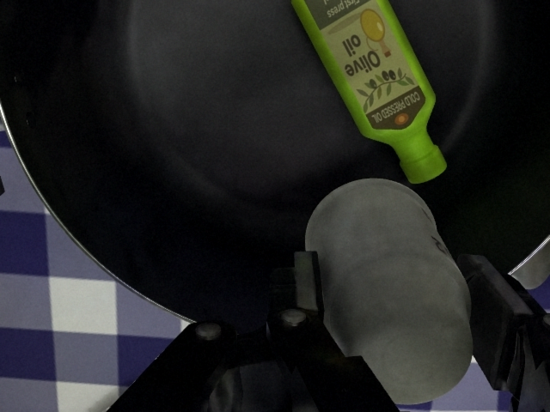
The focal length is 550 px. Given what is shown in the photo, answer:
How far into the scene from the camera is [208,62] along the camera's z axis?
308 millimetres

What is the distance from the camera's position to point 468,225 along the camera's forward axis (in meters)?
0.279

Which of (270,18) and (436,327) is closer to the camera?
(436,327)

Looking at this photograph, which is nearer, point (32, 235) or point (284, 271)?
point (284, 271)

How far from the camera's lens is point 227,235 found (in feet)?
1.071

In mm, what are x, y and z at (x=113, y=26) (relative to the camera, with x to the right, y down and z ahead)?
(-88, -98, 300)

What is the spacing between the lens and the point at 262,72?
1.014ft

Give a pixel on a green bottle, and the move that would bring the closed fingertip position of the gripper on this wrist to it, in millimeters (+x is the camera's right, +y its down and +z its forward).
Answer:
(363,76), offset (13, -88, 112)

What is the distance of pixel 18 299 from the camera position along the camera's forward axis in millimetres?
363

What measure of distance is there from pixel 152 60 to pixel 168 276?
12.6 centimetres

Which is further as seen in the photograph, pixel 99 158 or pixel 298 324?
pixel 99 158

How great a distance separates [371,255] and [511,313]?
35 mm

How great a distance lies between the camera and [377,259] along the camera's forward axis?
5.46 inches

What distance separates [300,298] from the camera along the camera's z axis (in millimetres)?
133

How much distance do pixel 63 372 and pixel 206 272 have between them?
0.169m

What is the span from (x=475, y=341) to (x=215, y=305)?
0.140 m

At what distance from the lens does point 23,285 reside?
0.360 m

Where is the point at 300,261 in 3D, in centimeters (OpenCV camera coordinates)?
(0.7, 1.5, 15.3)
